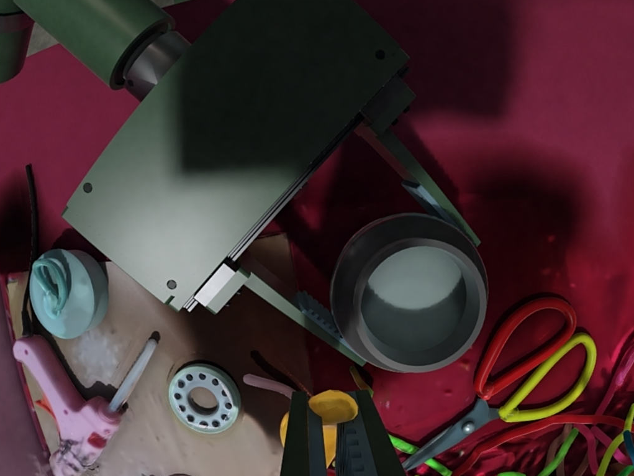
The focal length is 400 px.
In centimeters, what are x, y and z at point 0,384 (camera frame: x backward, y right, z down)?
(-25.7, -27.4, 12.9)

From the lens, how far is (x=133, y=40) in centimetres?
13.9

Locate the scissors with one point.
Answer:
(443, 441)

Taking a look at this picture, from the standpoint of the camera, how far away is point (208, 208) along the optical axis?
6.38 inches

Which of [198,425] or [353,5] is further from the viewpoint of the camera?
[198,425]

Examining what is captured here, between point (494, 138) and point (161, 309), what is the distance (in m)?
0.255

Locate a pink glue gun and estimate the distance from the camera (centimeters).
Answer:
(43, 363), 25.2 centimeters

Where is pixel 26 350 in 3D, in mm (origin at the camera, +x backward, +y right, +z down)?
(-251, -228, 89)

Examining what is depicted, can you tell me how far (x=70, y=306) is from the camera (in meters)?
0.244

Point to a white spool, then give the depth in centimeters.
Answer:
[221, 393], 25.6 centimeters

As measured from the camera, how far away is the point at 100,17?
5.26 inches

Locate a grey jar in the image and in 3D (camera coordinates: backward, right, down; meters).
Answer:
(389, 285), at (-0.194, 0.036, 0.023)

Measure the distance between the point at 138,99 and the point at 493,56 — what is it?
0.745 ft

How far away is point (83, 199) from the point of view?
0.152 meters

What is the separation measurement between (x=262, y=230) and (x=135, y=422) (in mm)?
183

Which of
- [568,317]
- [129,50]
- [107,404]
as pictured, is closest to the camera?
[129,50]

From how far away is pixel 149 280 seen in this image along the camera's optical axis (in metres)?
0.166

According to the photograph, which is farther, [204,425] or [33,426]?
[33,426]

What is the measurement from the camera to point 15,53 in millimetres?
175

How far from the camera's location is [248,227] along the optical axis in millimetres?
167

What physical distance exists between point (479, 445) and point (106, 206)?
0.914ft
